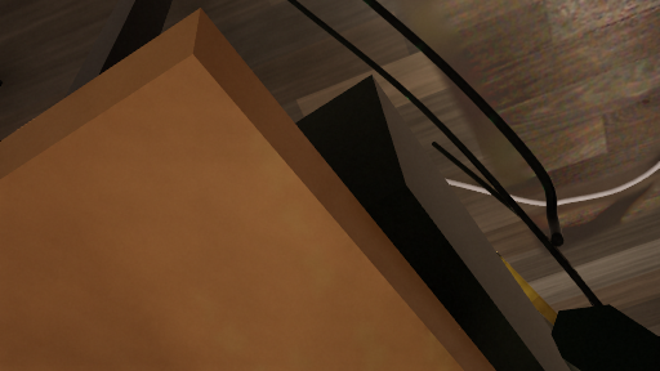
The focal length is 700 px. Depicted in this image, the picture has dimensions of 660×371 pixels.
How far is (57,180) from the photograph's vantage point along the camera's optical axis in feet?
0.338

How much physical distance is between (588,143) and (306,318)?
0.994 metres

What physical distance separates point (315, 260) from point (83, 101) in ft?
0.146

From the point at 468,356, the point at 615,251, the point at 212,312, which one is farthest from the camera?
the point at 615,251

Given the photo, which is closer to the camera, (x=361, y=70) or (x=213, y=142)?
(x=213, y=142)

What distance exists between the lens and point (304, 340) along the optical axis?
0.413 feet

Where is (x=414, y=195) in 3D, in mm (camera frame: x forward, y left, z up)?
(135, -16, -2)

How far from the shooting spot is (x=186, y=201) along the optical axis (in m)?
0.107

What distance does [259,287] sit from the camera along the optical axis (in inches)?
4.64

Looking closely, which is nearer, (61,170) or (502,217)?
(61,170)

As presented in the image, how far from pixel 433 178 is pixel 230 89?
3.31 inches

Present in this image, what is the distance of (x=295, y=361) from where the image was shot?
0.421 ft

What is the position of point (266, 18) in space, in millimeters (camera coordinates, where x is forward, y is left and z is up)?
(895, 82, 213)

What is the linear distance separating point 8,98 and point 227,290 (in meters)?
0.918

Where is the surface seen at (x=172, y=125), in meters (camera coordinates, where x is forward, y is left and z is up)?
(0.100, 0.023, 0.009)

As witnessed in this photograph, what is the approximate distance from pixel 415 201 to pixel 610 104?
955mm

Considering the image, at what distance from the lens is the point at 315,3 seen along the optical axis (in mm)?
889

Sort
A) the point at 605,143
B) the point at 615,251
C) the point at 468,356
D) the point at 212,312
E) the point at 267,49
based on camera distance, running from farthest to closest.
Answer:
the point at 615,251, the point at 605,143, the point at 267,49, the point at 468,356, the point at 212,312

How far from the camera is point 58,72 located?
2.999 ft

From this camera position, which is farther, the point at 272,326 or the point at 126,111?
the point at 272,326

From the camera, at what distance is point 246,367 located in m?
0.128

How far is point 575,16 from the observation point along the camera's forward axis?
3.031 feet

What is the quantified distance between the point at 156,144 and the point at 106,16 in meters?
0.843
